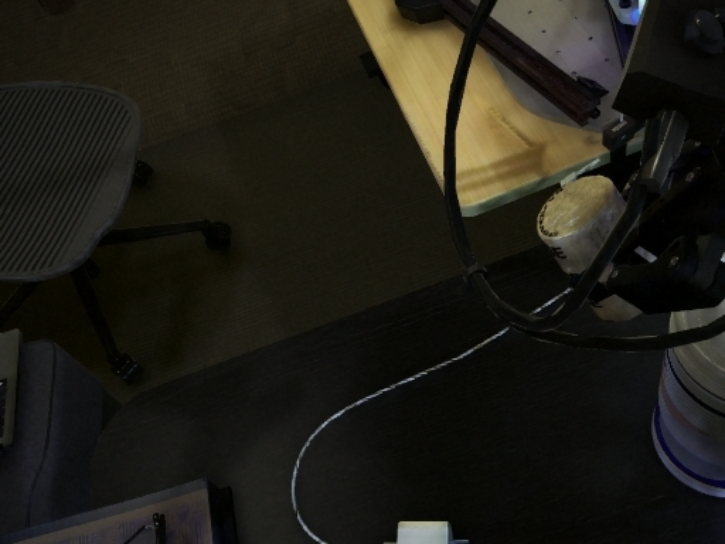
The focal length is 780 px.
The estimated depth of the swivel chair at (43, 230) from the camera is 1488 mm.
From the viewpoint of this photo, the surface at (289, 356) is 806 mm away.
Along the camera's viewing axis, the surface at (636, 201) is 260 mm out.
